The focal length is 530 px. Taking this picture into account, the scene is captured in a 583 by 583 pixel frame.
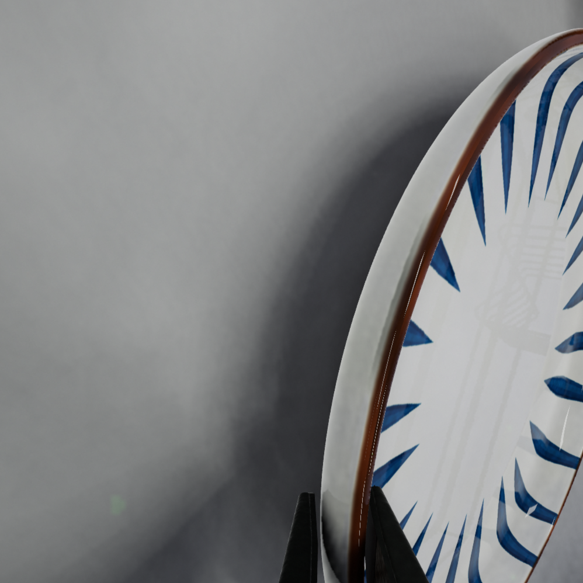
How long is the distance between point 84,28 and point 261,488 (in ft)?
0.40

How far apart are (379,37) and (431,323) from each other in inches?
3.18

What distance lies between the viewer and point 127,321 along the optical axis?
118 millimetres

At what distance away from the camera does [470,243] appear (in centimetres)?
13.9

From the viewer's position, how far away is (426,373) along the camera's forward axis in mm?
136

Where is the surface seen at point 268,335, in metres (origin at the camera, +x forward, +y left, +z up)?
(0.143, 0.006, -0.012)

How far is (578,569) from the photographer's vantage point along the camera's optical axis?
0.33 meters

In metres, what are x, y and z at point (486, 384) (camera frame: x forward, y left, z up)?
(0.169, -0.062, -0.030)

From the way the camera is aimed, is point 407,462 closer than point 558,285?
Yes

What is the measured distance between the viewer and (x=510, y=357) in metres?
0.18

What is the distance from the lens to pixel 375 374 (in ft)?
0.31

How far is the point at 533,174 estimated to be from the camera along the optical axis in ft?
0.53

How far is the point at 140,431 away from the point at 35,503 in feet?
0.08

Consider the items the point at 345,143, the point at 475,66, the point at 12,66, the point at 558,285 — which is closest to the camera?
the point at 12,66

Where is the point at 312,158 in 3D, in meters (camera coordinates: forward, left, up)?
(0.141, -0.006, 0.035)

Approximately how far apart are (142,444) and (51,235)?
0.175 feet

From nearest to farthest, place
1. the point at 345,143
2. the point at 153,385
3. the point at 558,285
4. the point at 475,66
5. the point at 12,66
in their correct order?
1. the point at 12,66
2. the point at 153,385
3. the point at 345,143
4. the point at 475,66
5. the point at 558,285

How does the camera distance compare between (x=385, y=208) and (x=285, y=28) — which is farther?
(x=385, y=208)

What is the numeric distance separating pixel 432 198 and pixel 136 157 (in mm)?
62

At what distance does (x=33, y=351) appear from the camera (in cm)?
10.7

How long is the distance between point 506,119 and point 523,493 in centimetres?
16.6

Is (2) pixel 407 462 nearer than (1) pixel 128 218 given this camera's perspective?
No

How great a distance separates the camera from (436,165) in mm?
102
